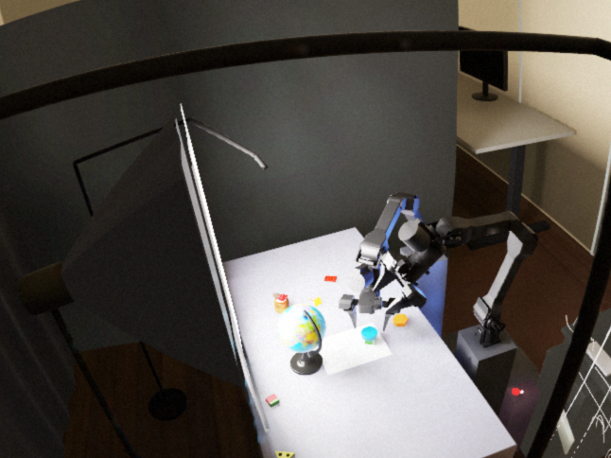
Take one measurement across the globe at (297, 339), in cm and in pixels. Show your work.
Physical size ≈ 12.2 cm
Opposite edges: (280, 339), (323, 339)
Size in pixels = 323 − 280 = 43 px
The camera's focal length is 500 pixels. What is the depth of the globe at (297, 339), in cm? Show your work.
Distance from the camera = focal length × physical size ÷ size in pixels = 500 × 12.2 ÷ 43 = 141.9 cm
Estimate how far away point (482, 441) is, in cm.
109.8
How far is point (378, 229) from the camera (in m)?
1.415
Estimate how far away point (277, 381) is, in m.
1.428
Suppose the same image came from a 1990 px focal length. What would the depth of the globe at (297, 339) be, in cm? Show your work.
Distance from the camera = focal length × physical size ÷ size in pixels = 1990 × 12.2 ÷ 43 = 564.6 cm
